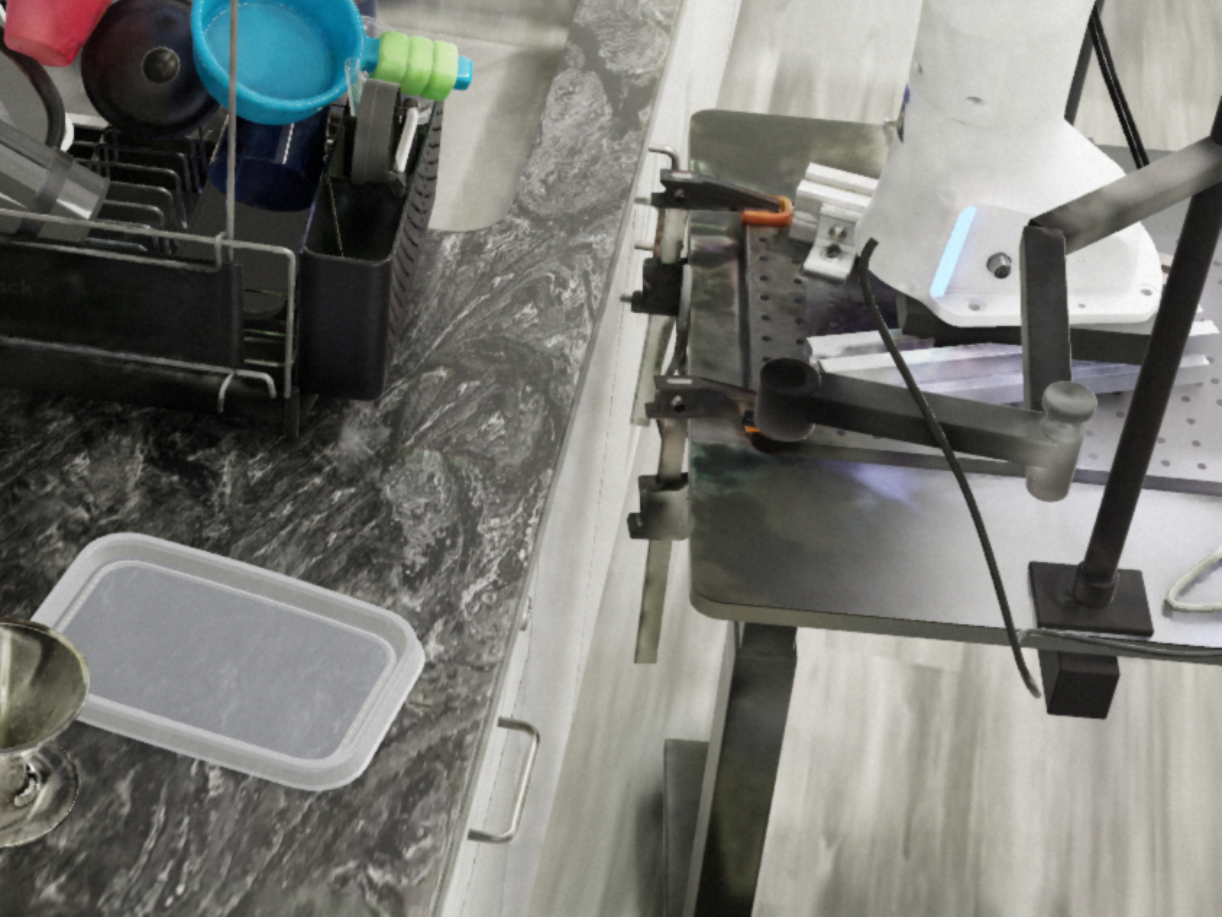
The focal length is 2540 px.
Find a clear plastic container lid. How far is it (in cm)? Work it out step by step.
Location: (162, 668)
Opposite edges: (41, 605), (396, 714)
Span in pixels = √((396 - 41)² + (714 - 605)²) = 371 px
Real span ≈ 23.1 cm
Distance = focal length × real span / span in pixels = 2540 × 23.1 / 371 = 158.2 cm
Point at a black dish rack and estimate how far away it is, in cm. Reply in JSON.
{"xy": [177, 335], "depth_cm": 163.5}
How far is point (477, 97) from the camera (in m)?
2.314
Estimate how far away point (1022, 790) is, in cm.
269.6
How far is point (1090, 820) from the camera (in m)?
2.669
